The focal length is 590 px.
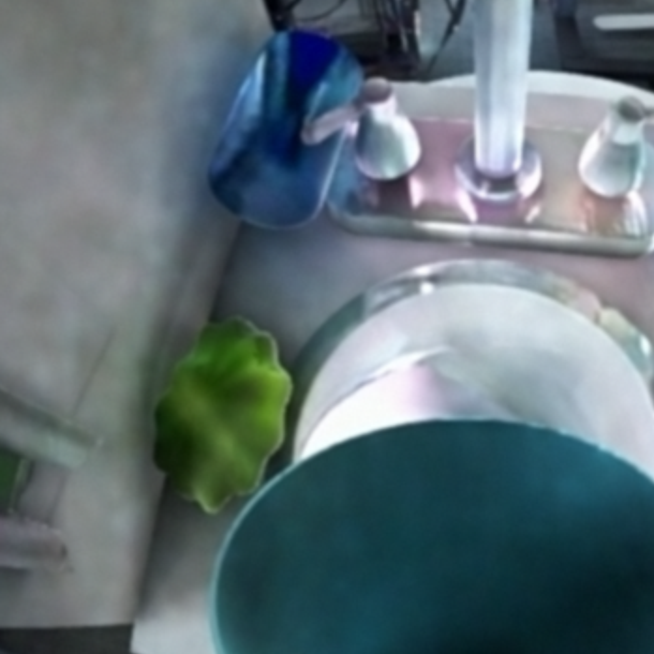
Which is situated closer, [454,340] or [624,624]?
[624,624]

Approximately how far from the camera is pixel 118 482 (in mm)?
212

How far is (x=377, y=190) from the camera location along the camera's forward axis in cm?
25.4

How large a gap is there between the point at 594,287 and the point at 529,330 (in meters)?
0.038

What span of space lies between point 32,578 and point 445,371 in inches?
7.88

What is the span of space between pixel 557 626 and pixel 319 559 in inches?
2.35

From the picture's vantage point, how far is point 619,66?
5.333 ft

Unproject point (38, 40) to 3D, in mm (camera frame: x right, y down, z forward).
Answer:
(-86, -76, 141)

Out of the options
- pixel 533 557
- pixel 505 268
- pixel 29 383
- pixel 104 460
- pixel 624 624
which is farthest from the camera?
pixel 505 268

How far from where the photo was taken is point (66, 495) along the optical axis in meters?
0.183

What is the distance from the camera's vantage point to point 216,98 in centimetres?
24.2

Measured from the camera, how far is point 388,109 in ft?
0.721

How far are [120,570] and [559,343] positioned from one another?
20.9 cm

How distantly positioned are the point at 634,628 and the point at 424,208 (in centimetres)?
18.8

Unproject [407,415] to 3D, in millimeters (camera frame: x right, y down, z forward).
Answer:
(38, 43, 281)

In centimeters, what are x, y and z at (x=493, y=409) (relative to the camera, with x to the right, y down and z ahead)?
(8.0, 4.1, 27.8)

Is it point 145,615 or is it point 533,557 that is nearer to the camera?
point 533,557

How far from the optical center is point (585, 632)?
11.3 centimetres

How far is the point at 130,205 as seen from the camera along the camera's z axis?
201 mm

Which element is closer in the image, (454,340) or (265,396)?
(265,396)

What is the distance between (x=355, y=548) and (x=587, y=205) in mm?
178

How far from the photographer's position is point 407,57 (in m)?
1.729

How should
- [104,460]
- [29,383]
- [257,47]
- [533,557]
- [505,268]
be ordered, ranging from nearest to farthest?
[533,557] → [29,383] → [104,460] → [505,268] → [257,47]
